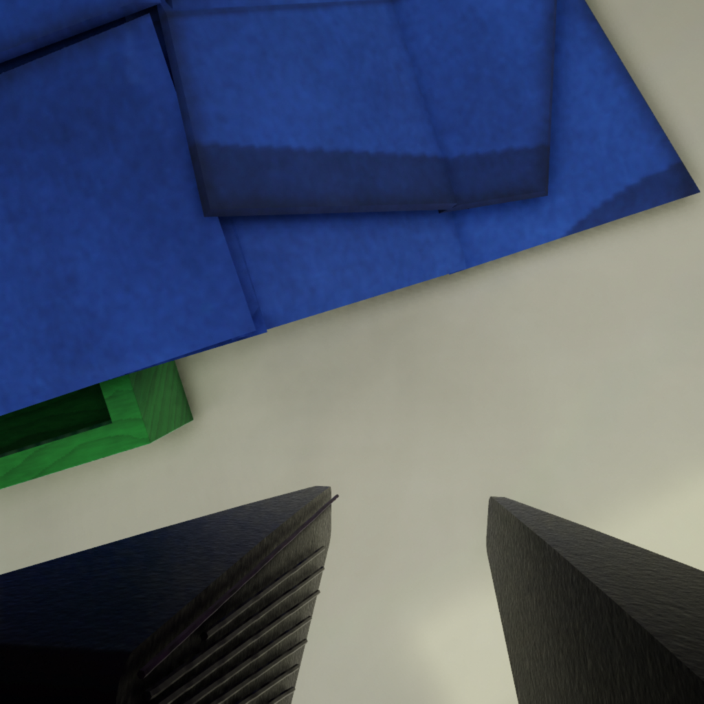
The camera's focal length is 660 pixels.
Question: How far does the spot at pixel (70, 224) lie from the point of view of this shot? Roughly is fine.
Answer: 16 centimeters.

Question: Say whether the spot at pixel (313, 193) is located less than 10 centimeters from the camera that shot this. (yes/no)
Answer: No.

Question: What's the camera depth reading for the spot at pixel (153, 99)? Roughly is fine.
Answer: 15 centimeters.

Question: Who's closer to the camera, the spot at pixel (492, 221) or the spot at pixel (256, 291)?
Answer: The spot at pixel (256, 291).

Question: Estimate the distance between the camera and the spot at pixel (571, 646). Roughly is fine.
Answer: 7 centimeters.

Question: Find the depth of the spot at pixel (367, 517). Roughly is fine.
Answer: 21 centimeters.

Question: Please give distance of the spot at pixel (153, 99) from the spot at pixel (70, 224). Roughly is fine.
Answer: 4 centimeters.

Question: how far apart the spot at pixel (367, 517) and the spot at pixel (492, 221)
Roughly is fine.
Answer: 10 centimeters.

